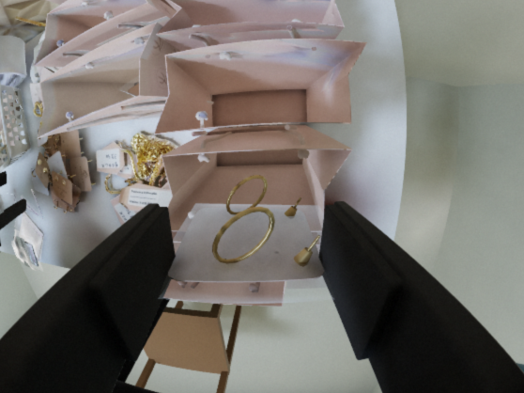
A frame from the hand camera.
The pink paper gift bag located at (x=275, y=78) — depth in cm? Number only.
18.8
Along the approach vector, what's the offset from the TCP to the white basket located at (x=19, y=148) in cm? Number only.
21.5
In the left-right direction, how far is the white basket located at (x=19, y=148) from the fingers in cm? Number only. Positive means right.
-38.5
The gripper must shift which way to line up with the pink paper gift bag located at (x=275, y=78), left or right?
right
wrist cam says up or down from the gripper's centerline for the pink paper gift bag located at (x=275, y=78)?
up
